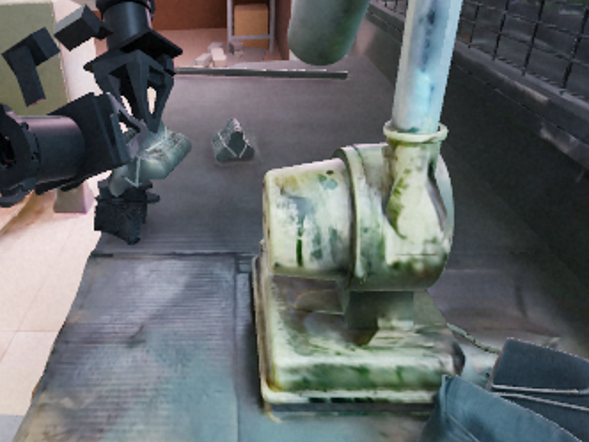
Q1. Does the stained yellow-green machine at (384,260) appear closer to the camera than the long thin rod at (194,70) in this picture? Write 1 for yes and 0 for no.
A1. 1

Q2. How much farther from the viewer is point (13,4) than point (188,98)? Reply in plain English.
A2. Roughly 0.535 meters farther from the camera.

Q3. Now determine: point (385,361) or point (474,311), which is farther from the camera? Reply in plain English.
A3. Point (474,311), I'd say.

Q4. Is point (437,126) in front of point (66,387), as seen from the camera? Write 1 for yes and 0 for no.
A4. 1

Q5. What depth would a depth sensor at the camera report for point (361,77)? Reply in plain English.
A5. Roughly 1.455 meters from the viewpoint.

Q6. I'd like to know the distance between the stained yellow-green machine at (384,260) and the long thin rod at (194,70). Reply in plain English.
A6. Straight line: 1.218 meters.

